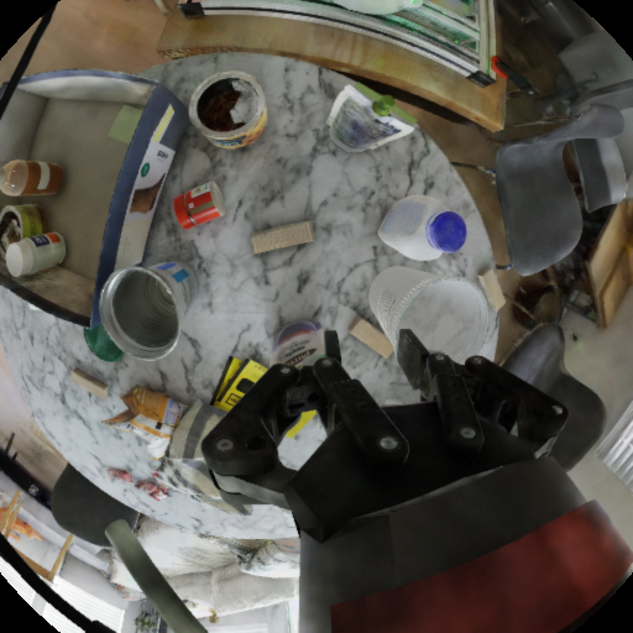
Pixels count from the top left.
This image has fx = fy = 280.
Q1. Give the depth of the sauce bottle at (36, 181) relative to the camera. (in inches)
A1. About 8.1 inches.

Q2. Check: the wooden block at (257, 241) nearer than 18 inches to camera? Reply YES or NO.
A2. YES.

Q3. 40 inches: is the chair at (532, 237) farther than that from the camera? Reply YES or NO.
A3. NO.

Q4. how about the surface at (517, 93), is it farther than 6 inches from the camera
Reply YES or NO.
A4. YES.

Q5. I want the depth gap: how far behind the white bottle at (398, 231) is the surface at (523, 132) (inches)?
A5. About 26.6 inches.

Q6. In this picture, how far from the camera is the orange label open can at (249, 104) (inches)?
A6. About 10.2 inches.

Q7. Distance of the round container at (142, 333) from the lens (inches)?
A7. About 11.0 inches.

